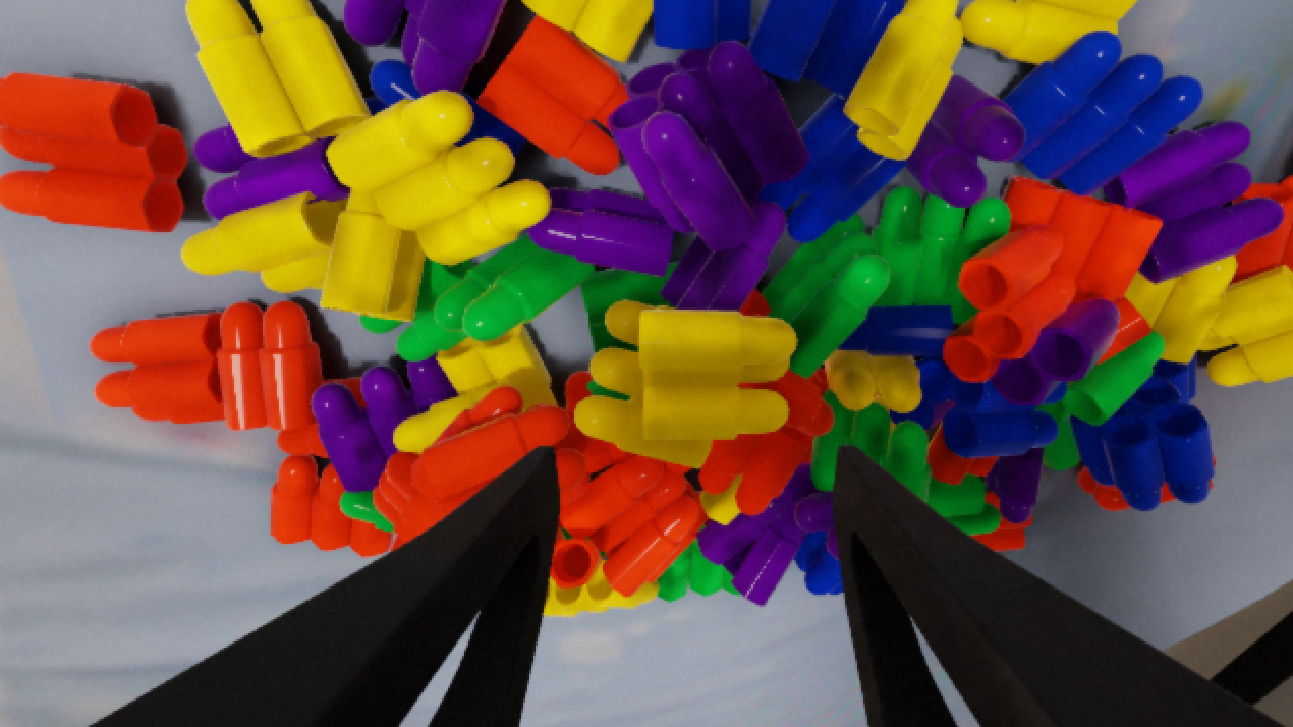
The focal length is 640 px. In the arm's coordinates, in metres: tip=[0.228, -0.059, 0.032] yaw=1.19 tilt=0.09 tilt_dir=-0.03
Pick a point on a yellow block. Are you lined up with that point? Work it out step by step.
Yellow block: at (701, 379)
Spot straight below the gripper: (693, 329)
Error right in the image ≈ 0.002 m
Error up in the image ≈ -0.019 m
Image right, in the arm's axes = (cos(yaw), sin(yaw)) = (cos(1.19), sin(1.19)) = (0.372, 0.928)
Image up, in the arm's axes = (-sin(yaw), cos(yaw)) = (-0.928, 0.372)
Move = error right × image right + error up × image up = 0.002 × (0.372, 0.928) + (-0.019) × (-0.928, 0.372) = (0.018, -0.005) m
Goal = tip + move = (0.228, -0.059) + (0.018, -0.005) = (0.246, -0.064) m
Distance to move = √(0.018² + (-0.005)²) = 0.019 m
Lined up (within 0.02 m)? 0.019 < 0.02, so yes
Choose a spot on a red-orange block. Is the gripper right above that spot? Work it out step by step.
Red-orange block: at (573, 88)
Spot straight below the gripper: (693, 329)
Error right in the image ≈ -0.030 m
Error up in the image ≈ 0.047 m
Image right, in the arm's axes = (cos(yaw), sin(yaw)) = (cos(1.19), sin(1.19)) = (0.372, 0.928)
Image up, in the arm's axes = (-sin(yaw), cos(yaw)) = (-0.928, 0.372)
Move = error right × image right + error up × image up = -0.030 × (0.372, 0.928) + 0.047 × (-0.928, 0.372) = (-0.055, -0.010) m
Goal = tip + move = (0.228, -0.059) + (-0.055, -0.010) = (0.173, -0.069) m
Distance to move = √((-0.055)² + (-0.010)²) = 0.056 m
Lined up (within 0.02 m)? 0.056 ≥ 0.02, so no
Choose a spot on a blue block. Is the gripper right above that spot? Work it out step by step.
Blue block: at (697, 15)
Spot straight below the gripper: (693, 329)
Error right in the image ≈ 0.001 m
Error up in the image ≈ 0.066 m
Image right, in the arm's axes = (cos(yaw), sin(yaw)) = (cos(1.19), sin(1.19)) = (0.372, 0.928)
Image up, in the arm's axes = (-sin(yaw), cos(yaw)) = (-0.928, 0.372)
Move = error right × image right + error up × image up = 0.001 × (0.372, 0.928) + 0.066 × (-0.928, 0.372) = (-0.061, 0.025) m
Goal = tip + move = (0.228, -0.059) + (-0.061, 0.025) = (0.167, -0.034) m
Distance to move = √((-0.061)² + 0.025²) = 0.066 m
Lined up (within 0.02 m)? 0.066 ≥ 0.02, so no
